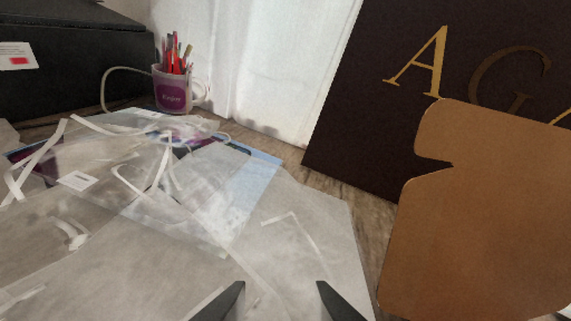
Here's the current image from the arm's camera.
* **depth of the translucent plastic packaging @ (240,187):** 28 centimeters
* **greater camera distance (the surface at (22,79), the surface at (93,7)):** the surface at (93,7)
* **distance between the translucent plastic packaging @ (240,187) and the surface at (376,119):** 28 centimeters
